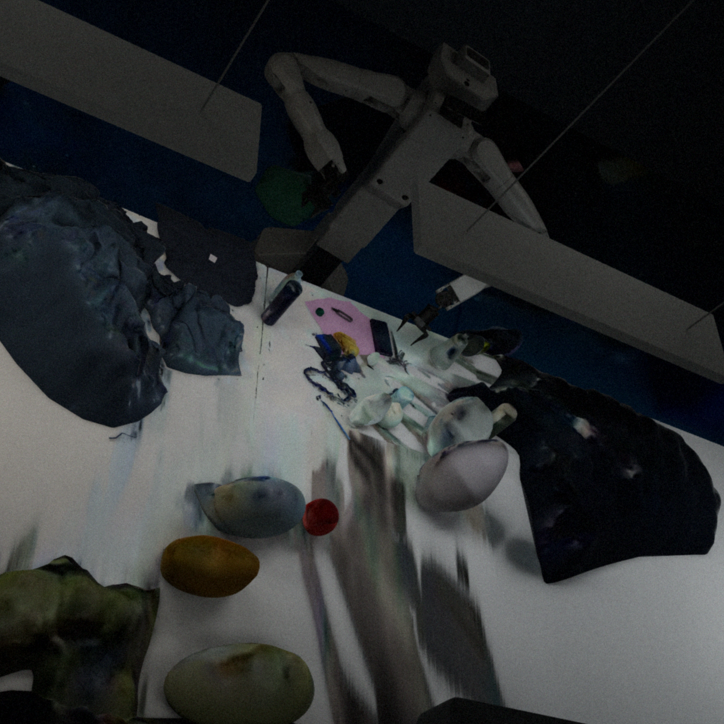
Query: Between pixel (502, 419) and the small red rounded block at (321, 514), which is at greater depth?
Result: Pixel (502, 419).
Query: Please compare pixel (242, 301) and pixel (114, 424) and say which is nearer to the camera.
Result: Pixel (114, 424).
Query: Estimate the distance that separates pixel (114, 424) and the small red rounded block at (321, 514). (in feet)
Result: 2.4 ft.
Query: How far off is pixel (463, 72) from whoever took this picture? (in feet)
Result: 12.4 ft.
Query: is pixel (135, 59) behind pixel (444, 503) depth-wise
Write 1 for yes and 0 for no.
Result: 0
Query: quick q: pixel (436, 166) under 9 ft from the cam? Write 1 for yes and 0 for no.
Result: 0
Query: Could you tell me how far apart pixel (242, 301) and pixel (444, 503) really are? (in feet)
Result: 3.5 ft.
